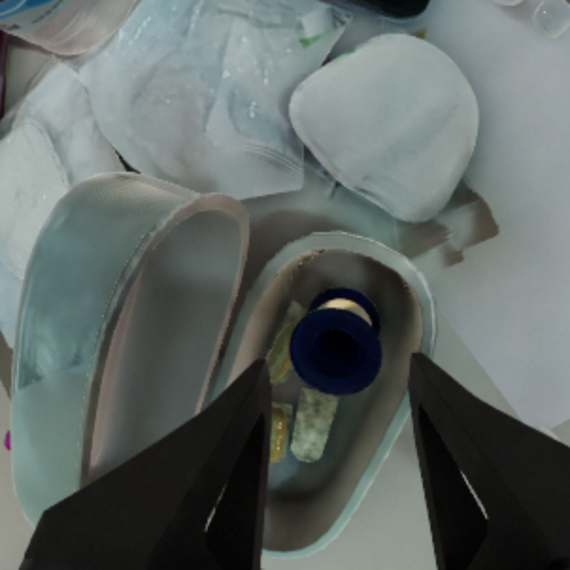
From the viewpoint of this photo, the little glass vial @ (559, 19) is 115 mm away.
From the viewpoint of this photo, the surface at (19, 159) is 189 mm away.
From the viewpoint of this photo, the surface at (384, 442) is 139 mm away.
From the viewpoint of this photo, the surface at (0, 244) is 201 mm away.
From the viewpoint of this photo, the surface at (121, 470) is 60 mm away.
From the viewpoint of this photo, the surface at (257, 0) is 155 mm away.
The photo places the surface at (206, 374) at a depth of 143 mm.
